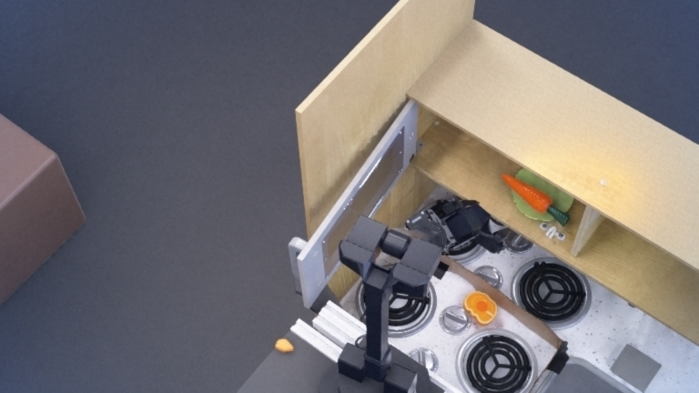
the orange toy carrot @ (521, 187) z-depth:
1.66 m.
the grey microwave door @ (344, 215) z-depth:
1.52 m.
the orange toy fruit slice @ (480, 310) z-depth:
1.83 m.
